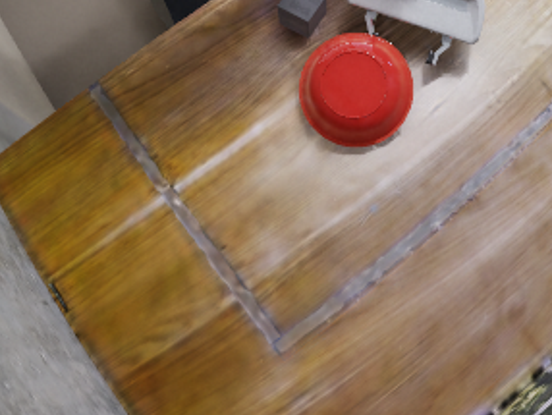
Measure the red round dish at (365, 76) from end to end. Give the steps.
Actual size ≈ 16.1 cm
Edges: (299, 89), (413, 89)
Apparent size = 413 − 299 = 114 px
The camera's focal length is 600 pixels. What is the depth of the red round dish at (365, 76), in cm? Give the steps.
Distance = focal length × actual size / apparent size = 600 × 16.1 / 114 = 84.7 cm
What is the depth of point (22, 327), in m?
0.664
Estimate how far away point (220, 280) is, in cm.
79.9
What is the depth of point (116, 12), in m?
1.961
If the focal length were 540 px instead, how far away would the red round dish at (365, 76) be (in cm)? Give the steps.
Distance = focal length × actual size / apparent size = 540 × 16.1 / 114 = 76.3 cm
